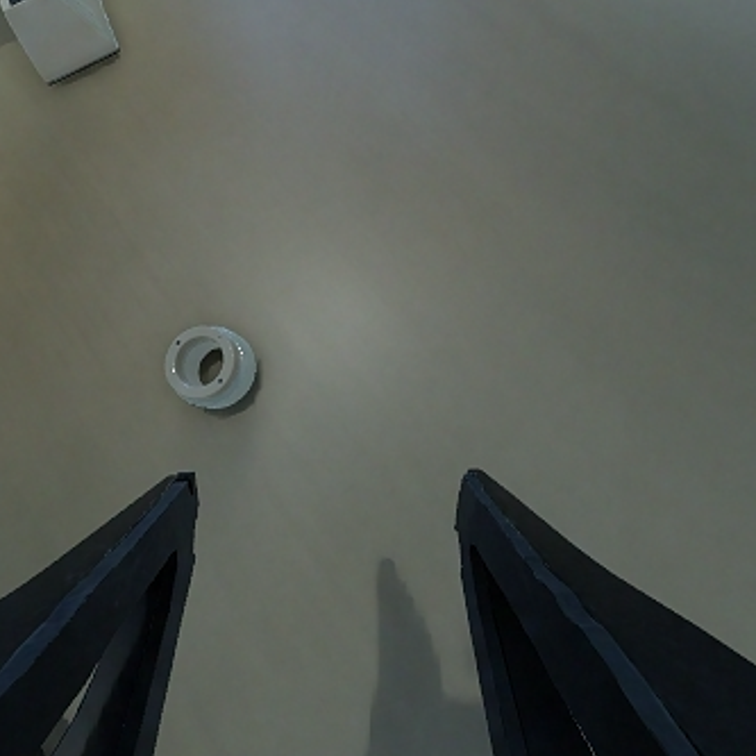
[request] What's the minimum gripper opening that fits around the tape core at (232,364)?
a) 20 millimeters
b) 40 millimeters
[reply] b
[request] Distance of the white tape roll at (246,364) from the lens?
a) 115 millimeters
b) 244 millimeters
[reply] b
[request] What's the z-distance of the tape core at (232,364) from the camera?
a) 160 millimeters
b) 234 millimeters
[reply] b
